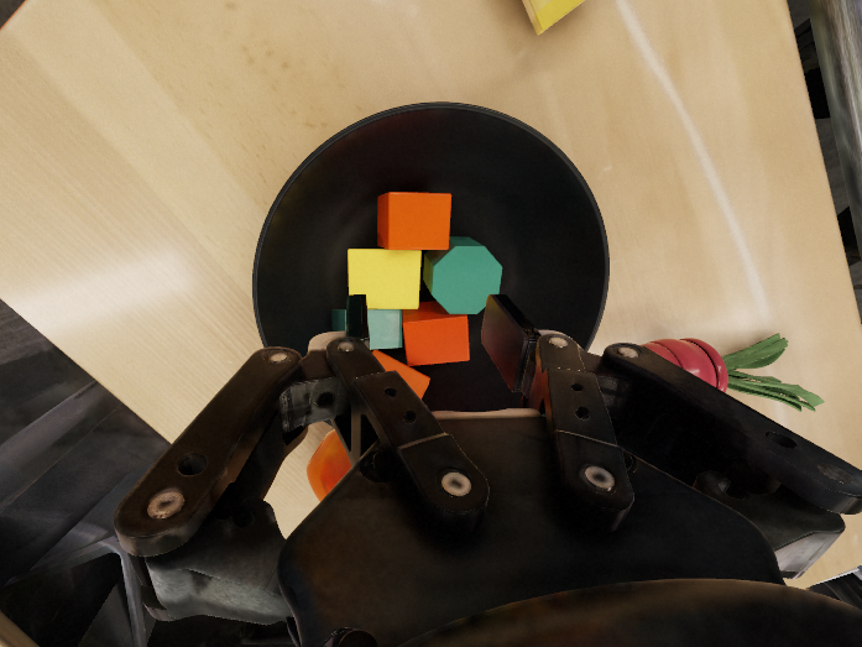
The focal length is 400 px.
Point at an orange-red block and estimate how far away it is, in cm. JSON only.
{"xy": [428, 327], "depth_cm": 22.3}
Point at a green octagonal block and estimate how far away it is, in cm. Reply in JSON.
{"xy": [471, 285], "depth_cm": 21.5}
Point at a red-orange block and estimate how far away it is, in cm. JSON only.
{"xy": [409, 209], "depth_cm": 19.9}
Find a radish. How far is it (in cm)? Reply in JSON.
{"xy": [769, 386], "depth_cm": 26.5}
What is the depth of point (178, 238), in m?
0.238
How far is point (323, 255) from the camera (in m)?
0.235
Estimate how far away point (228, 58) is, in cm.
20.5
